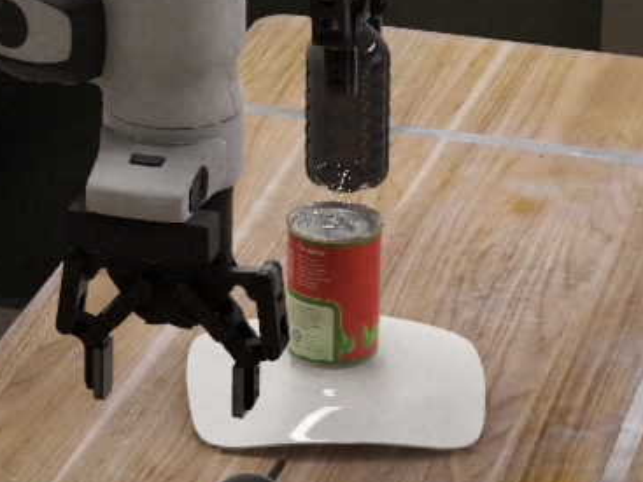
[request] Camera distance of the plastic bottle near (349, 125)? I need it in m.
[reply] approximately 3.07 m
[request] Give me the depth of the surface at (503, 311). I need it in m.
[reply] approximately 3.31 m
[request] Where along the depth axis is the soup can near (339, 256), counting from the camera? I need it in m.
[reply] approximately 3.11 m
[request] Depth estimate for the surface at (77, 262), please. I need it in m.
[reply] approximately 2.83 m
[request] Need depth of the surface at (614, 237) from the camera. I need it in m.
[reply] approximately 3.44 m
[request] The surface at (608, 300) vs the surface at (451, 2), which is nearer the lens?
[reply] the surface at (608, 300)
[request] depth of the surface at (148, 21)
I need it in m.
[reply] approximately 2.71 m
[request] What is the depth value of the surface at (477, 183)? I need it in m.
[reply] approximately 3.53 m
